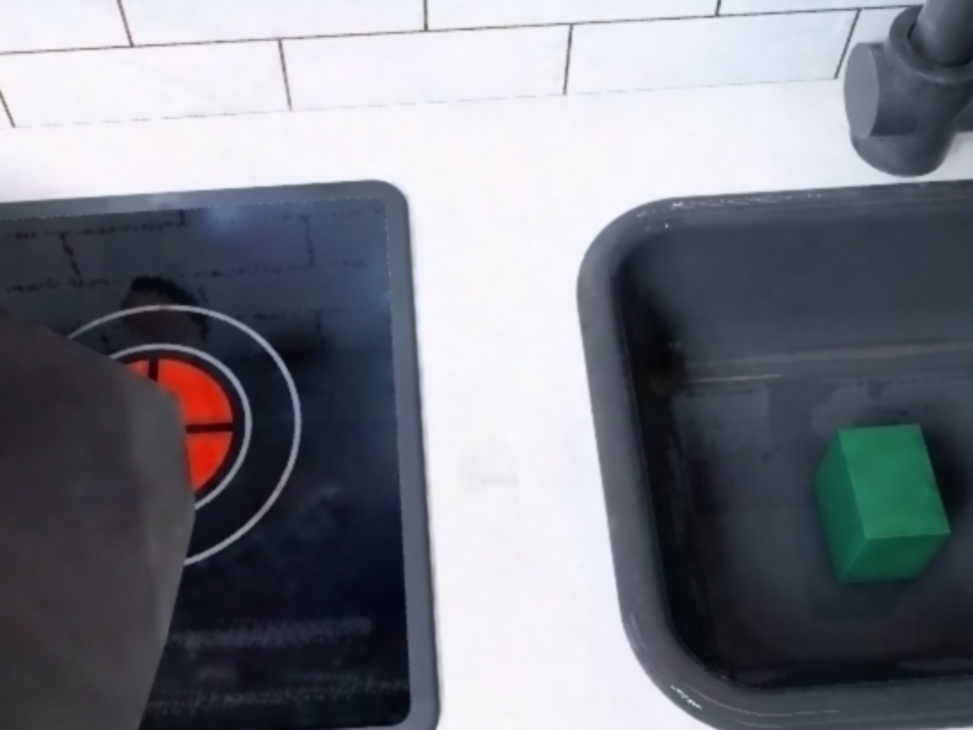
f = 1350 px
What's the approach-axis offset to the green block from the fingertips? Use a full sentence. Depth-wise, along the approach, the green block lies in front of the fingers by 25.1 centimetres.
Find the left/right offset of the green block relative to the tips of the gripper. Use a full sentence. The side-to-side move that centers the gripper on the green block is 12.8 centimetres to the right.
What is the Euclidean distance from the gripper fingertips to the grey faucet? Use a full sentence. The Euclidean distance from the gripper fingertips to the grey faucet is 36.5 centimetres.
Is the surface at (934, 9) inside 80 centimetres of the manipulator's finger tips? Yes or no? yes
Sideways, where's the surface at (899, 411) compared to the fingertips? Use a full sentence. Laterally, the surface at (899, 411) lies away from the gripper tips by 14.8 centimetres to the right.
